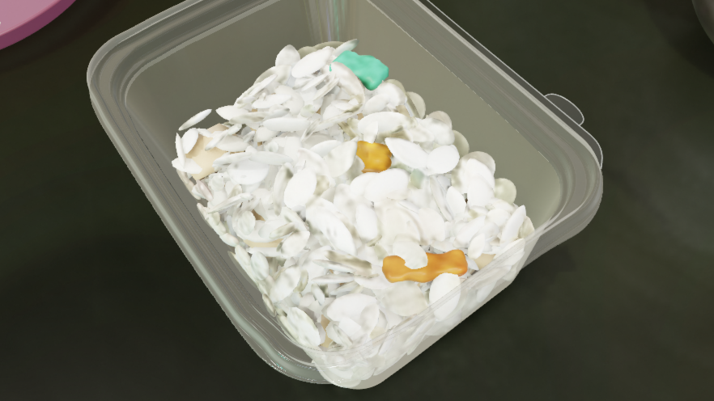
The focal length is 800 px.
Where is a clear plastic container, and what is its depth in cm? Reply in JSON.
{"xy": [182, 57], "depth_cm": 34.7}
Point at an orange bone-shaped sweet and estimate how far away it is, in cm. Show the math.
Pixel: (439, 263)
Opposite edges: (382, 271), (467, 263)
Size in pixels = √((467 - 382)² + (271 - 263)²) = 85 px
Physical size ≈ 3.2 cm
Depth = focal length · physical size / size in pixels = 800 · 3.2 / 85 = 30.1 cm
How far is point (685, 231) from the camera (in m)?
0.335
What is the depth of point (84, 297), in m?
0.340
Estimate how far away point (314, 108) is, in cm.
34.4
